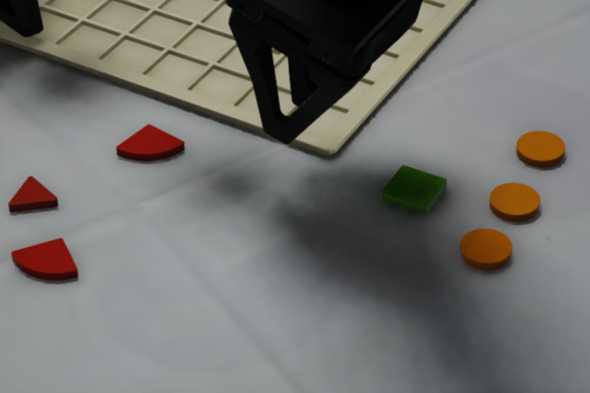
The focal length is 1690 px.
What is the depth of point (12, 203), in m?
0.843
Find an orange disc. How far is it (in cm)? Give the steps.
Location: (509, 194)
Endpoints: (489, 202), (540, 202)
Apparent size = 540 - 489 = 51 px
Actual size ≈ 2.6 cm
Depth = focal length * actual size / apparent size = 1690 * 2.6 / 51 = 86.2 cm
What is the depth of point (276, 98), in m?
0.821
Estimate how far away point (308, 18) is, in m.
0.745
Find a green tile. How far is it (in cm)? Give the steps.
Location: (413, 194)
Endpoints: (389, 181), (438, 197)
Apparent size = sqrt((438 - 389)^2 + (197 - 181)^2) = 52 px
Actual size ≈ 2.7 cm
Depth = focal length * actual size / apparent size = 1690 * 2.7 / 52 = 87.8 cm
